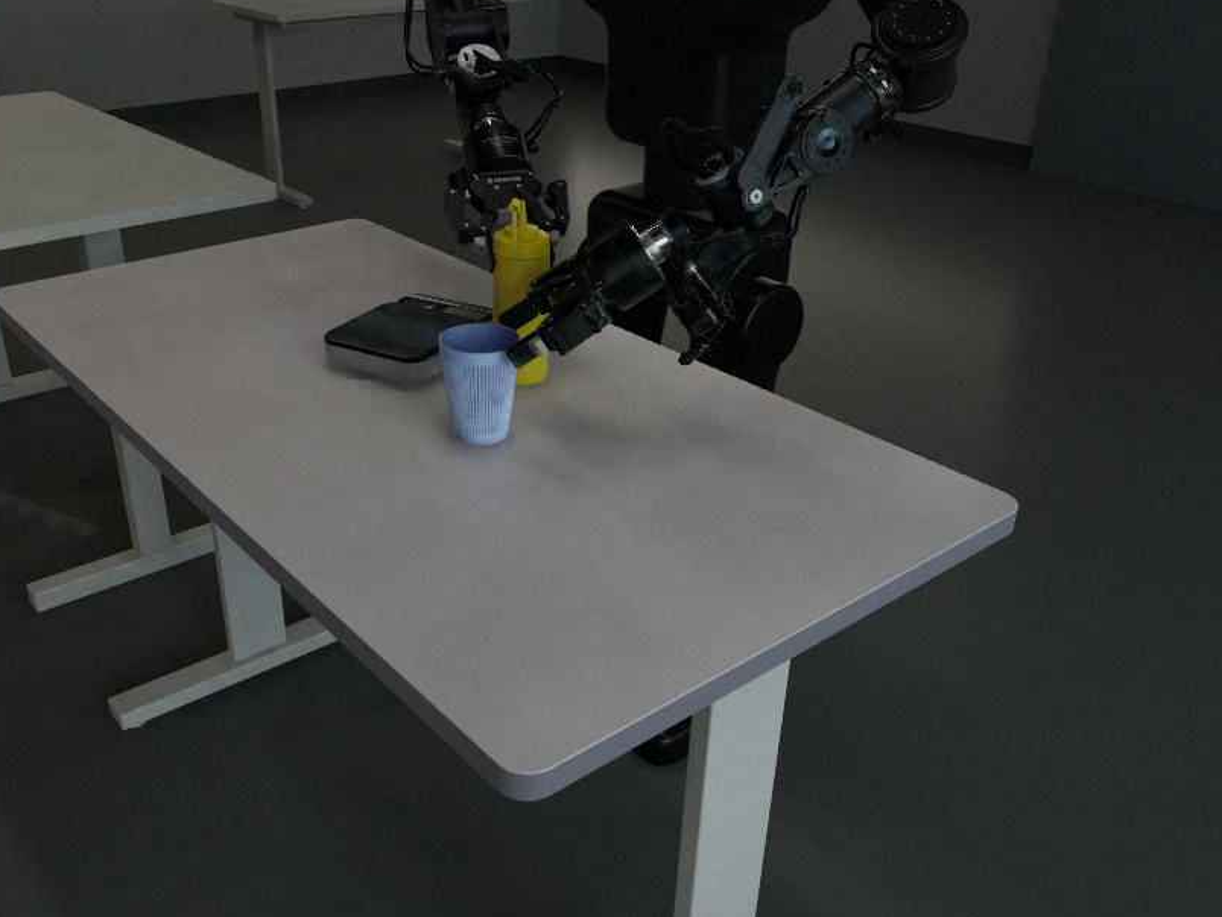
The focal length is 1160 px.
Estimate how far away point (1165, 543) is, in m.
2.420
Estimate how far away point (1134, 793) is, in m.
1.779
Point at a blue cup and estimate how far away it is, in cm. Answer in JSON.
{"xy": [478, 393], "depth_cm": 114.1}
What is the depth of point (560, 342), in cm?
107.9
